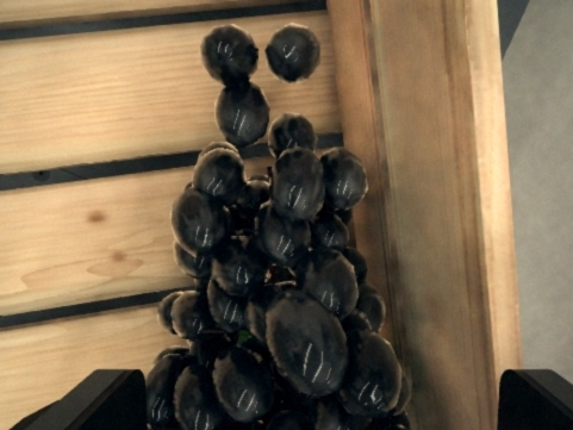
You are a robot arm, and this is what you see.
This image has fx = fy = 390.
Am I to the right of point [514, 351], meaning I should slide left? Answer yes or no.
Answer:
no
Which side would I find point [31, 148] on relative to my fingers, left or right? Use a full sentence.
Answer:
With the gripper as reference, point [31, 148] sits to the left.
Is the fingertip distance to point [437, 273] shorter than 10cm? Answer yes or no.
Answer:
yes
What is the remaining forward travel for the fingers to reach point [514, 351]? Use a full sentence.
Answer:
Only counting the approach direction, point [514, 351] is forward of the fingertip plane by 2.5cm.
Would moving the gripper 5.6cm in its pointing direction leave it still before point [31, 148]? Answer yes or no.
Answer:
yes
